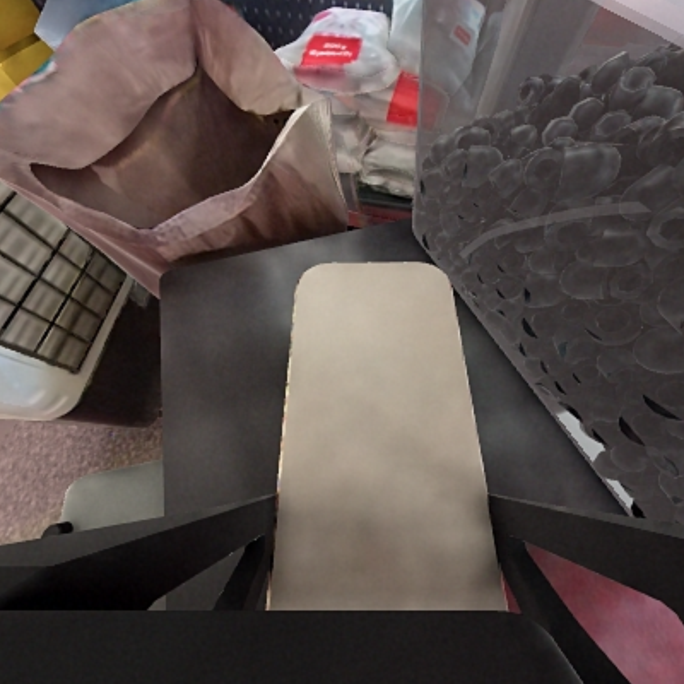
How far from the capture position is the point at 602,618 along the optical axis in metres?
0.110

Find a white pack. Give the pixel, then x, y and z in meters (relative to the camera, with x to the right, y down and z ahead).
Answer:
[327,53], at (-0.015, -0.472, 0.460)

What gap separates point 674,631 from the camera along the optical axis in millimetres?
105

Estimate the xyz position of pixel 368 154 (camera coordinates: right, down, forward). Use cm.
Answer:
(6.7, -39.3, 57.5)

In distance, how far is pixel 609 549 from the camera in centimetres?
4.3

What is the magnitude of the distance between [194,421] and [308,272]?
4.54 inches

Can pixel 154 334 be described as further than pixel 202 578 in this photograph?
Yes

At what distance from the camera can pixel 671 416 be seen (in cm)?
8.5

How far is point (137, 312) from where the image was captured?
0.761m

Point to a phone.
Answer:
(373, 361)

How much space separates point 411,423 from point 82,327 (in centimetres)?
76.5

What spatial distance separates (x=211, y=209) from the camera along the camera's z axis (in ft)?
0.671

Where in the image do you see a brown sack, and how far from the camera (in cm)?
(197, 94), 45.4 cm

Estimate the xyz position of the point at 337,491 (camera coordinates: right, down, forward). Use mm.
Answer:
(0, 52, 89)

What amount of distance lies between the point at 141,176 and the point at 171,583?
498mm

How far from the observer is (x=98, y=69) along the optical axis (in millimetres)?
338

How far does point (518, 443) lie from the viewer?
146 mm

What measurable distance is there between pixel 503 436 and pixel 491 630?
0.158 meters

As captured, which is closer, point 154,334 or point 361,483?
point 361,483
